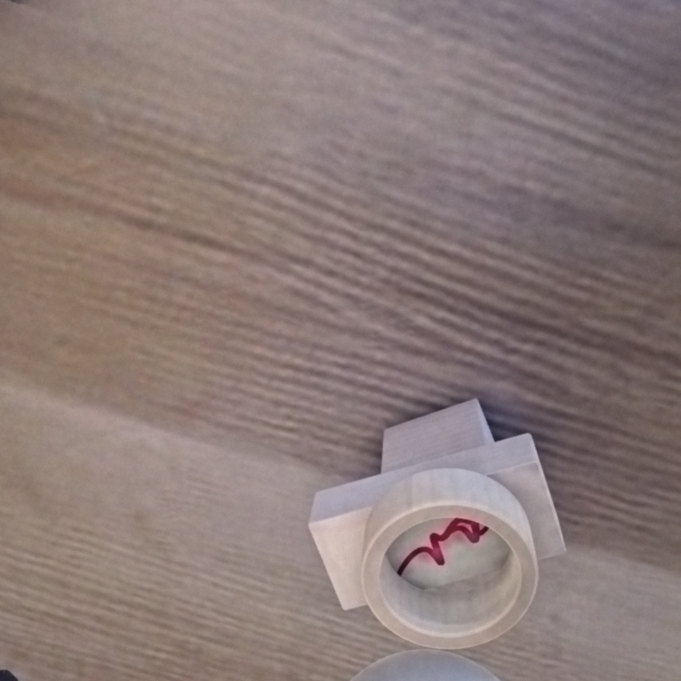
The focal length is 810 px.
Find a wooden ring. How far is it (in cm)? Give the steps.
Pixel: (514, 588)
Edge pixels: (449, 468), (449, 648)
Apparent size = 648 − 468 = 180 px
Physical size ≈ 4.4 cm
Depth = focal length × physical size / apparent size = 810 × 4.4 / 180 = 19.8 cm
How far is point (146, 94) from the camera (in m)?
0.220
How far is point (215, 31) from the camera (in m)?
0.214
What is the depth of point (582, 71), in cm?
21.6
